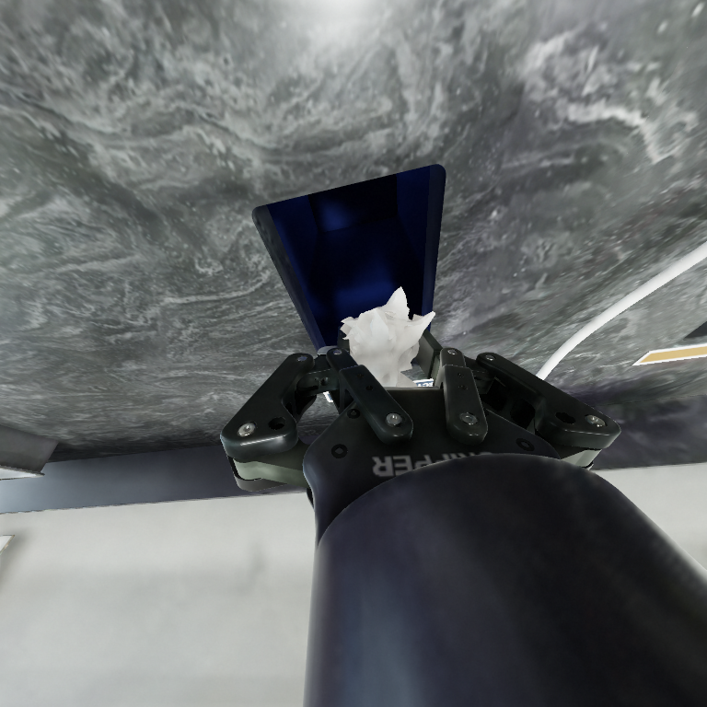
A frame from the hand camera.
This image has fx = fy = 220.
<question>Could you estimate how far the white power cable near (681, 267) is from the camera in centimeters? Number only.</question>
<answer>16.7</answer>
<question>How far is the white power cable near (681, 267) from the spot at (84, 600) in centimeters? Number only.</question>
<answer>88.5</answer>
<question>So how far away from us is the spot at (100, 43) in this picture in centimeters? Number only.</question>
<answer>10.2</answer>
<question>How much larger is the depth of the spot at (84, 600) than that of the spot at (76, 295) in centimeters? Number only.</question>
<answer>18.5</answer>
<question>Compared with the spot at (413, 284), is the spot at (184, 291) closer to the camera?</question>
<answer>yes</answer>
<question>The spot at (133, 356) is it farther from camera than the spot at (387, 195)?</question>
<answer>no</answer>
<question>How long would a straight line from the spot at (133, 356) to the spot at (184, 291) be in centimeters? Number only.</question>
<answer>14.1</answer>
<question>In three-dimensional space, how far apart are the spot at (413, 284) and the spot at (76, 295) in centimeters? Number only.</question>
<answer>55.7</answer>
